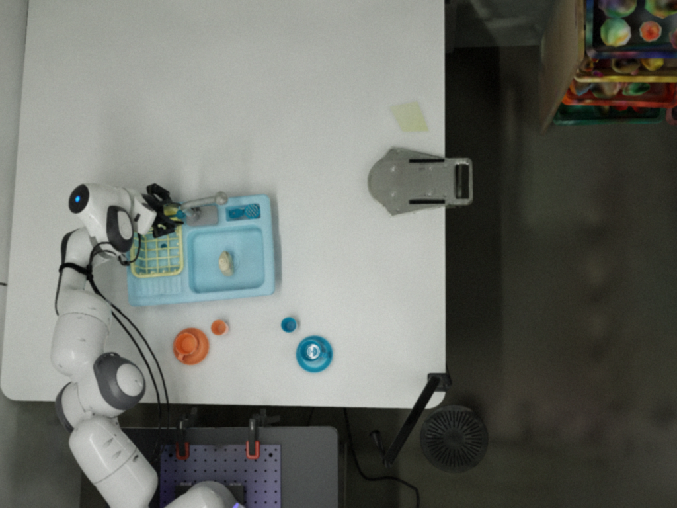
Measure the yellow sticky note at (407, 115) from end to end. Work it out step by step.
True size ≈ 8.4 cm
Edge pixels: (403, 103), (414, 131)
Apparent size = √((414 - 403)² + (131 - 103)²) = 30 px
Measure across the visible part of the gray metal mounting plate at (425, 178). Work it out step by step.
True size ≈ 16.4 cm
Edge pixels: (418, 152), (420, 212)
Apparent size = √((420 - 418)² + (212 - 152)²) = 60 px
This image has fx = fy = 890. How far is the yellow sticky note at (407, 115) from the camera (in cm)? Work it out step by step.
Distance from the camera = focal length × true size / apparent size = 890 × 8.4 / 30 = 249.2 cm
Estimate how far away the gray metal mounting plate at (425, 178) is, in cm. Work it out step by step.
Distance from the camera = focal length × true size / apparent size = 890 × 16.4 / 60 = 243.3 cm
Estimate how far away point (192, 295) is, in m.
2.317
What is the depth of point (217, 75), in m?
2.502
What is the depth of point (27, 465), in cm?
261.7
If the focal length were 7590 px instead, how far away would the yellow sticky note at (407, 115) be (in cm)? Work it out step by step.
Distance from the camera = focal length × true size / apparent size = 7590 × 8.4 / 30 = 2125.2 cm
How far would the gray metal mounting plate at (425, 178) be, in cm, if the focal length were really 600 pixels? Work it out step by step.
Distance from the camera = focal length × true size / apparent size = 600 × 16.4 / 60 = 164.0 cm
